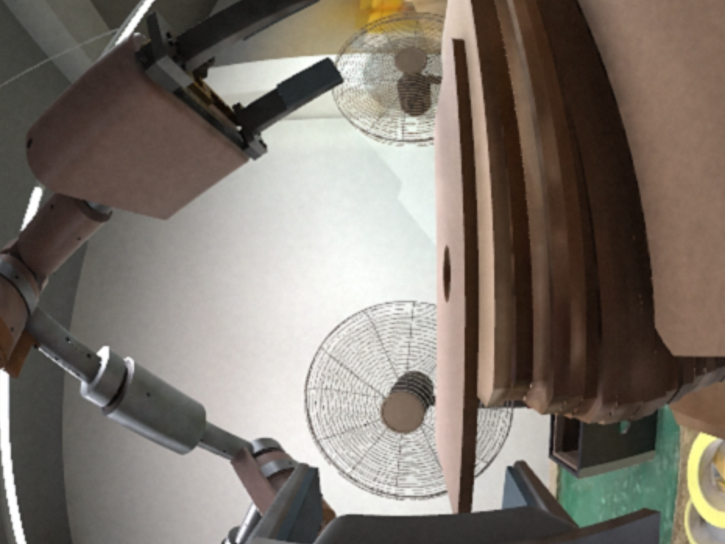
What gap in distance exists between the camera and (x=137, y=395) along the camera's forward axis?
0.252 metres

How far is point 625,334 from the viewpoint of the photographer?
80 mm

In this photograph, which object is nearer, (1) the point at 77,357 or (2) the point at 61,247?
(2) the point at 61,247

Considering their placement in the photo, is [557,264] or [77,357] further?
[77,357]

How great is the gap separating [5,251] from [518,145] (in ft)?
1.138

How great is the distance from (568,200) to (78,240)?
282 mm

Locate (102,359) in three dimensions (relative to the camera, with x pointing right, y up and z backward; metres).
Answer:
(-0.223, -0.078, -0.249)

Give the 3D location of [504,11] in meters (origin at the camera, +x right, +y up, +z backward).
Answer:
(0.050, 0.095, -0.100)

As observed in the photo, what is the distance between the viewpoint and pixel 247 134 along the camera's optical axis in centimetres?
23.0

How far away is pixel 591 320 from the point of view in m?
0.084

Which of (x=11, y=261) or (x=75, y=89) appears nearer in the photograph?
(x=75, y=89)

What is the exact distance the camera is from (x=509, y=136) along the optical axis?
94 mm

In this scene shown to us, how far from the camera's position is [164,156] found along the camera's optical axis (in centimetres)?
18.1

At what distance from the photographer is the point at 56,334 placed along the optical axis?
0.212m

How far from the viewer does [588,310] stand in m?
0.085

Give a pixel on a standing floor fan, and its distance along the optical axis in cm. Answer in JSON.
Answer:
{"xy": [398, 451], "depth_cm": 105.3}

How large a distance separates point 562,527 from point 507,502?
0.310ft

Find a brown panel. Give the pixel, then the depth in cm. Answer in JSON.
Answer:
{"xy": [465, 279], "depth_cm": 11.2}

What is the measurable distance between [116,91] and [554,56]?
0.599 ft
